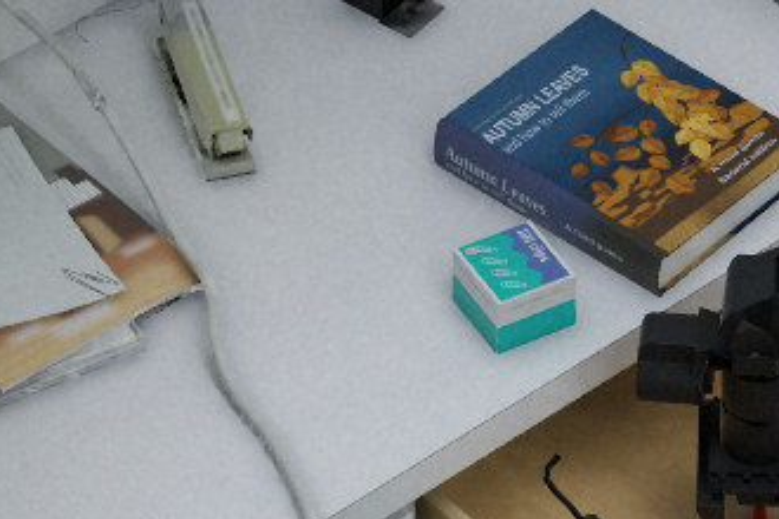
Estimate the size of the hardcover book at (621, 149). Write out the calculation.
True size ≈ 24.4 cm
Edge pixels: (498, 76), (747, 225)
Size in pixels = √((747 - 498)² + (225 - 76)²) = 290 px
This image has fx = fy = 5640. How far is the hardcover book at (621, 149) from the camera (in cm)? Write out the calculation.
Distance = focal length · true size / size in pixels = 5640 · 24.4 / 290 = 474.5 cm
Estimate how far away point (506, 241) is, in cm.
445.3
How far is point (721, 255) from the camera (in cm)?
452.9
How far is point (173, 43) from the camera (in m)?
4.61
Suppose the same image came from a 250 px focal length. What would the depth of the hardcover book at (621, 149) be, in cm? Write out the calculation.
Distance = focal length · true size / size in pixels = 250 · 24.4 / 290 = 21.0 cm
